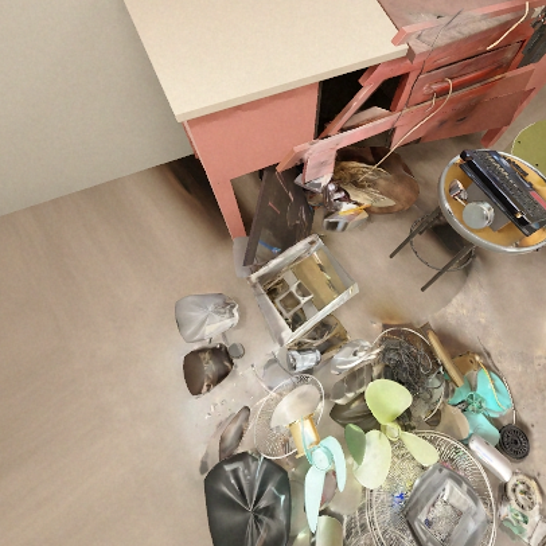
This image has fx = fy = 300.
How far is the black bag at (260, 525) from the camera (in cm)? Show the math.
True size ≈ 25.3 cm
Opposite edges: (209, 531), (290, 522)
Size in the image = √((290 − 209)² + (531 − 522)²) = 81 px
Distance from the camera = focal length × true size ÷ size in the image = 300 × 25.3 ÷ 81 = 93.7 cm
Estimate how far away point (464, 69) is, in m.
1.020
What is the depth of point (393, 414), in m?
1.007
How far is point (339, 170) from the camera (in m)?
1.416
